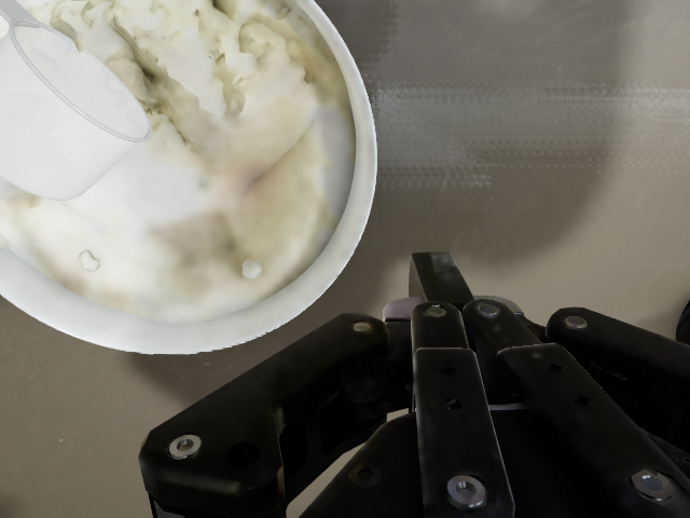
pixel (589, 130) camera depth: 29.2 cm
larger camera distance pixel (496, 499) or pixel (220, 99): pixel (220, 99)
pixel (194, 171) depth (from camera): 24.3 cm
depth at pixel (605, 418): 8.4 cm
